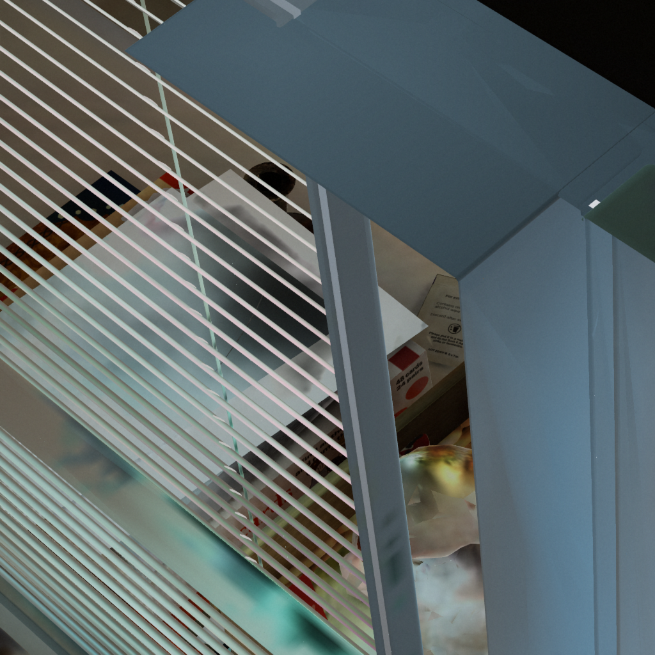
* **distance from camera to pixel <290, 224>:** 1.84 m
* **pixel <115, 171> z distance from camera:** 2.06 m
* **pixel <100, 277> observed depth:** 1.83 m
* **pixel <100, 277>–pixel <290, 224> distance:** 0.14 m
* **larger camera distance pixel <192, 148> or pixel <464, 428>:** pixel <192, 148>
